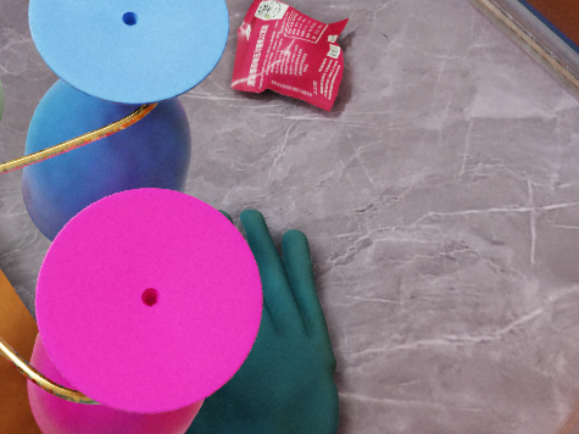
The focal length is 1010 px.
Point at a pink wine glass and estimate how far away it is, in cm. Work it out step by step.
Pixel: (178, 288)
Opposite edges: (46, 252), (213, 393)
Apparent size = √((213 − 46)² + (393 − 252)²) = 219 px
Real size ≈ 7.1 cm
Distance from the camera = focal length × real size / apparent size = 1010 × 7.1 / 219 = 32.7 cm
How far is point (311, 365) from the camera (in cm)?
65.6
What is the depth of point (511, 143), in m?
0.78
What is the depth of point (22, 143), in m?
0.70
